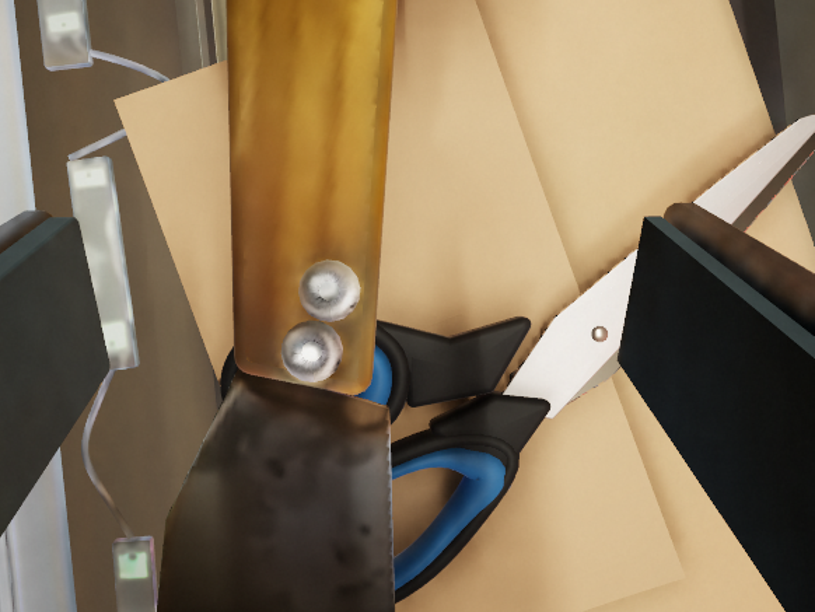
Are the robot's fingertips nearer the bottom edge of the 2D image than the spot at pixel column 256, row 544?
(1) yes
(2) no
2
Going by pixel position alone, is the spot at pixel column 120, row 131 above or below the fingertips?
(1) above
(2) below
1
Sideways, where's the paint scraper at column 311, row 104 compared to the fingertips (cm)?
Left: 1.0cm.
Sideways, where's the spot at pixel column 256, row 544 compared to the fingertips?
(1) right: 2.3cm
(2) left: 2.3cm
2
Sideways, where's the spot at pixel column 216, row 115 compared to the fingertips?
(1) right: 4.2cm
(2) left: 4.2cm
2
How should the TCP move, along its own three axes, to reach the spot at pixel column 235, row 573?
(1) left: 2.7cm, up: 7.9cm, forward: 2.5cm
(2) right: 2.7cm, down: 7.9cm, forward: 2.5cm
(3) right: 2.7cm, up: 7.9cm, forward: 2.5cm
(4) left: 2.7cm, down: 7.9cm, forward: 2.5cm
4
